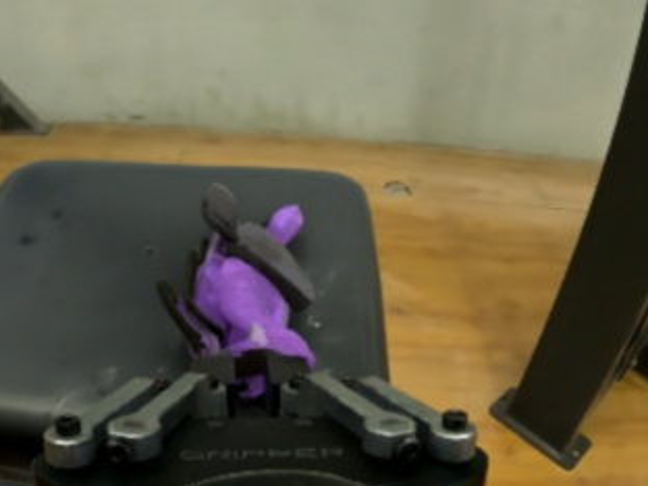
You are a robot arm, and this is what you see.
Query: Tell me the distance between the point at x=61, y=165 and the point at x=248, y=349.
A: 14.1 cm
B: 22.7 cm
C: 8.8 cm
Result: B: 22.7 cm
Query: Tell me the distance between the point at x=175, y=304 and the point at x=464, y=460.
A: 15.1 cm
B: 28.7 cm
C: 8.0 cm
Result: A: 15.1 cm
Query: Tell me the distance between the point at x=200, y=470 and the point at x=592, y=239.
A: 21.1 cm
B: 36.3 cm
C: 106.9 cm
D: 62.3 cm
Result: D: 62.3 cm
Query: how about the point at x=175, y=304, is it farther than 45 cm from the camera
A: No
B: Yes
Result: A: No
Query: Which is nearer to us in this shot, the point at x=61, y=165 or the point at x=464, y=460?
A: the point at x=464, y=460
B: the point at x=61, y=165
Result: A: the point at x=464, y=460
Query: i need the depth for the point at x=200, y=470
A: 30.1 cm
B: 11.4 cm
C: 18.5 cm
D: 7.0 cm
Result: B: 11.4 cm
